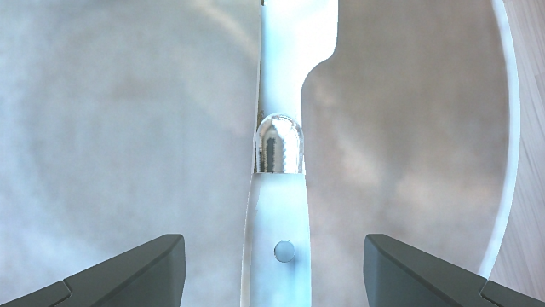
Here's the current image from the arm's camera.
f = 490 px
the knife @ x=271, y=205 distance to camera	0.113 m
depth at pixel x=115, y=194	0.185 m
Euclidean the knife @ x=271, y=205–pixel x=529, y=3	0.227 m
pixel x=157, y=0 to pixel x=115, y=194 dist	0.076 m
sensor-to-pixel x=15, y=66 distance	0.171 m
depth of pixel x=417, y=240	0.164 m
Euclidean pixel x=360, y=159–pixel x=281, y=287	0.091 m
